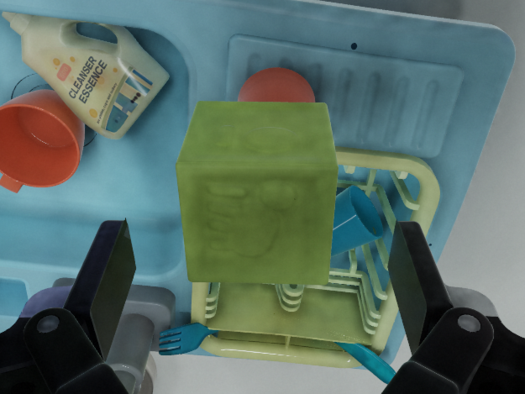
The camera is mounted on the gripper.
**Question:** What is the remaining forward travel for the fingers to reach the blue utensil at x=358, y=354 (cm)? Roughly is fine.
**Answer:** 10 centimeters

**Question:** How far in the gripper's pointing direction does the blue toy fork lie beyond the fingertips (cm)? Roughly is fine.
**Answer:** 9 centimeters

**Question:** How much more must the gripper move forward for its fingers to be level with the orange container at x=18, y=128 (cm)? Roughly is fine.
**Answer:** 17 centimeters

